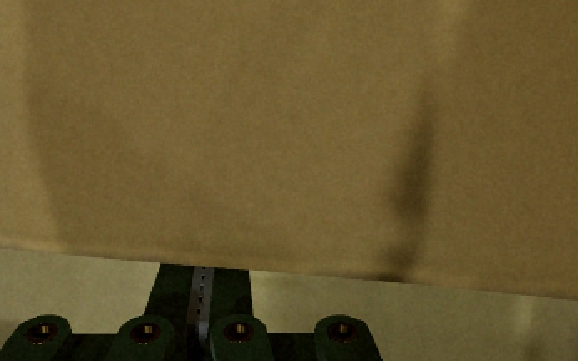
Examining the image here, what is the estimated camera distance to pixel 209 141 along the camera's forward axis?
0.16 meters

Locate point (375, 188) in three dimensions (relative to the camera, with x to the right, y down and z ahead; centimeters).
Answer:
(1.9, 0.1, 15.4)

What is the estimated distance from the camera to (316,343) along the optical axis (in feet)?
0.45

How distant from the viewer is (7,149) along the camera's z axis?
0.17 metres

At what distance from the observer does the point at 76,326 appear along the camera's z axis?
1.352 ft

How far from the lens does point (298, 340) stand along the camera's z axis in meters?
0.14

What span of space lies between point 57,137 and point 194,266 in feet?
0.15

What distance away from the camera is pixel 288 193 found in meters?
0.16

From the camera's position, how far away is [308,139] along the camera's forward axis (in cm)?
15.6

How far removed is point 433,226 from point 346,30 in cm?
4.6

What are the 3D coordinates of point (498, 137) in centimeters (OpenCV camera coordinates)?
(4.3, -0.9, 14.8)

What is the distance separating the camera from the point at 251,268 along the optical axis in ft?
0.53

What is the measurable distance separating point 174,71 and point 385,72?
1.88 inches

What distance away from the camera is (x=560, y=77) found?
0.14 meters

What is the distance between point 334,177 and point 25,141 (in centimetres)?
7.6

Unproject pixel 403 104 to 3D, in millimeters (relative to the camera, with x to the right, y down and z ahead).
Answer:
(24, -16, 151)

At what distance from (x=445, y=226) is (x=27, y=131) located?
101 millimetres

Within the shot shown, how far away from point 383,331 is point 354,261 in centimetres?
22.0
